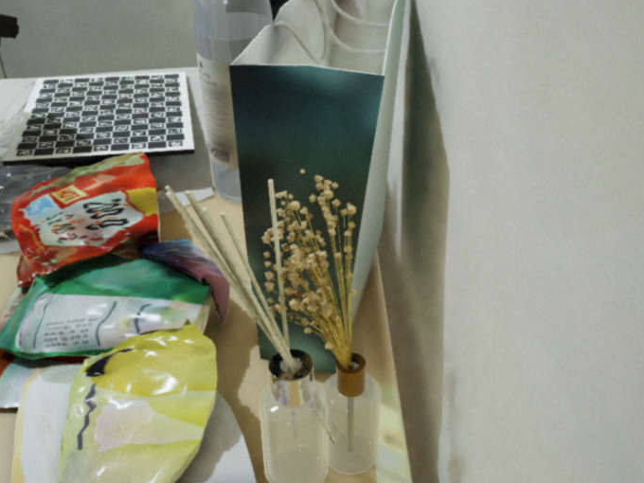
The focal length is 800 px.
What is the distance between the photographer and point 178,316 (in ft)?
2.124

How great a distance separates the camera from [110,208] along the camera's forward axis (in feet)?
2.511

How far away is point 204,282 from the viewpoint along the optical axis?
2.251ft

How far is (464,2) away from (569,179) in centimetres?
20.8

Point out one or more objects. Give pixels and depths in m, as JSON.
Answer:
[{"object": "red snack bag", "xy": [122, 185], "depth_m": 0.810}, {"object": "yellow snack bag", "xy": [151, 444], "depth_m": 0.548}, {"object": "reed diffuser", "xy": [287, 423], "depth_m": 0.534}]

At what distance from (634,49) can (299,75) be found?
0.328 m

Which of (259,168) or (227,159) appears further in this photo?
(227,159)

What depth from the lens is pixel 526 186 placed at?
1.154 feet

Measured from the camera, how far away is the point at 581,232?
11.11 inches

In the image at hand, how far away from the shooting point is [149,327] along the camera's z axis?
2.123 ft

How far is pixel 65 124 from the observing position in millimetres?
955

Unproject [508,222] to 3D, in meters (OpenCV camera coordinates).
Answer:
(0.090, -0.009, 0.386)

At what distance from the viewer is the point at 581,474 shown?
11.59 inches

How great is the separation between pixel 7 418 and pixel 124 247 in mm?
177

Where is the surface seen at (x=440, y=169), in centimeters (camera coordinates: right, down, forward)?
(8.5, -5.2, 57.2)

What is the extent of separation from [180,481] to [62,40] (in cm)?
230.0

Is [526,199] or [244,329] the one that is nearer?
[526,199]
